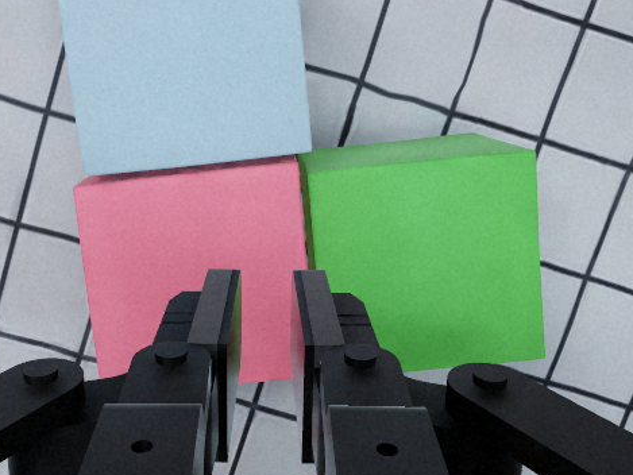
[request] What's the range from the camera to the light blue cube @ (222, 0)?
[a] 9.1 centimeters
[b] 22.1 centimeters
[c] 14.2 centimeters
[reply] b
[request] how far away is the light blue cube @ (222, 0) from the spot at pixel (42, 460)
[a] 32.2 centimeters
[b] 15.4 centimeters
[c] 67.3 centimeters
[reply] b
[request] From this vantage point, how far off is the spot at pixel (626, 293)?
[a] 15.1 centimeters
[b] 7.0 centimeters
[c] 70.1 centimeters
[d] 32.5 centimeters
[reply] d
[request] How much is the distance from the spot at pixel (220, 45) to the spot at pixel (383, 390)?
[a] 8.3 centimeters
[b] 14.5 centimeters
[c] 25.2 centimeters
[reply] b
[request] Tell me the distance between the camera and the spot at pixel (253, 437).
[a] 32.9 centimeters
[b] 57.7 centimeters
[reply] a
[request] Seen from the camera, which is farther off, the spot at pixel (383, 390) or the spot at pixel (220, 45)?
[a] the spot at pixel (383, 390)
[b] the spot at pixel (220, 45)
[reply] b
